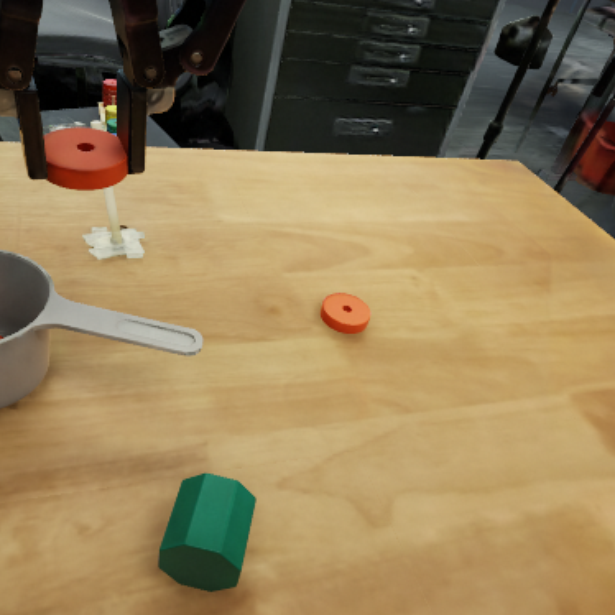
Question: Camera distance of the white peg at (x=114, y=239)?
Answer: Roughly 17.7 inches.

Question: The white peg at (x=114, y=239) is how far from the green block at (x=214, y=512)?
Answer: Roughly 10.4 inches.

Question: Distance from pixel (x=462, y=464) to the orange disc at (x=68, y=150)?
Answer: Roughly 11.2 inches.

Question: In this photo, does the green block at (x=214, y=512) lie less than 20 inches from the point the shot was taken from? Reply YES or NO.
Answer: YES.

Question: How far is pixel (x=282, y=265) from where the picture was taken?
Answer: Roughly 19.1 inches.

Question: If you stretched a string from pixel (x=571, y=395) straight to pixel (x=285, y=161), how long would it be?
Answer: Roughly 14.5 inches.

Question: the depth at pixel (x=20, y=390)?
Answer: Roughly 12.5 inches.

